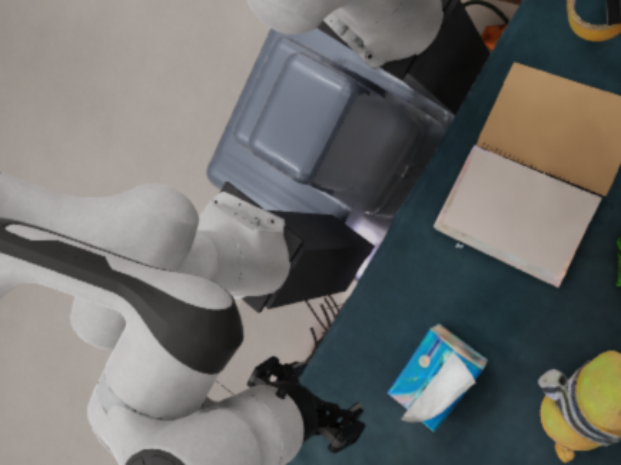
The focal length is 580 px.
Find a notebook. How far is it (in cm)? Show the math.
Location: (521, 226)
Endpoints: (496, 258), (581, 84)
Apparent size = sqrt((581 - 496)^2 + (258 - 84)^2) = 194 px
Real size ≈ 29.1 cm
Depth = focal length * real size / apparent size = 580 * 29.1 / 194 = 87.0 cm
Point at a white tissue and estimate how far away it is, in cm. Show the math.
Location: (460, 375)
Endpoints: (421, 421), (464, 365)
Apparent size = sqrt((464 - 421)^2 + (421 - 365)^2) = 71 px
Real size ≈ 10.9 cm
Depth = focal length * real size / apparent size = 580 * 10.9 / 71 = 89.0 cm
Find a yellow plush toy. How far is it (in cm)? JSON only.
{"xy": [574, 421], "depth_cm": 81.8}
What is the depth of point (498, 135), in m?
0.925
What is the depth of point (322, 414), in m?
0.674
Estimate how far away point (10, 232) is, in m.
0.498
